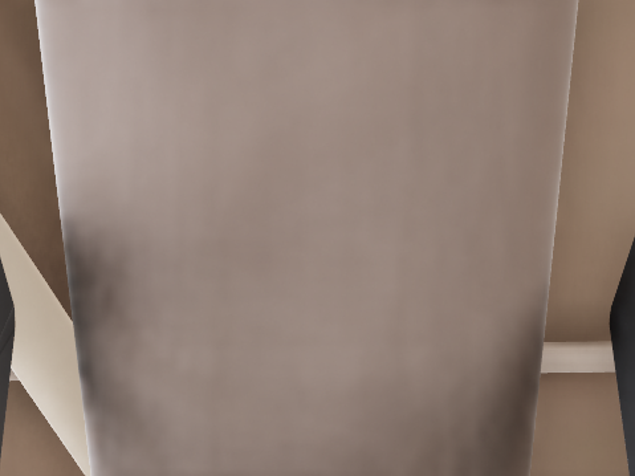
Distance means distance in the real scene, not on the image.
The direct distance between point 94,411 and point 90,203 works out to 23 millimeters.
Point 90,203 lies at roughly 90 millimeters from the camera.
In this image, the depth of point 297,208 is roughly 87 millimeters.
Point 94,411 has a depth from the camera of 101 millimeters.
The segment joining point 461,0 and point 249,110 has a length of 19 millimeters.
